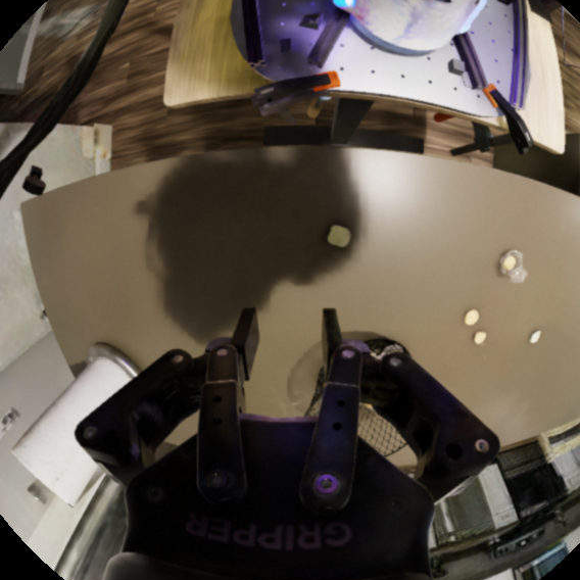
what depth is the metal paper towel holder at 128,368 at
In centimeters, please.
Approximately 42.5 cm

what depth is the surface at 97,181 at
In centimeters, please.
Approximately 30.9 cm

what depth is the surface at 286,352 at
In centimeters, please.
Approximately 38.4 cm

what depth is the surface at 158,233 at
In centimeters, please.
Approximately 33.2 cm

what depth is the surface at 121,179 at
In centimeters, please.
Approximately 30.5 cm

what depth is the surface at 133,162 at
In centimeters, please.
Approximately 116.1 cm

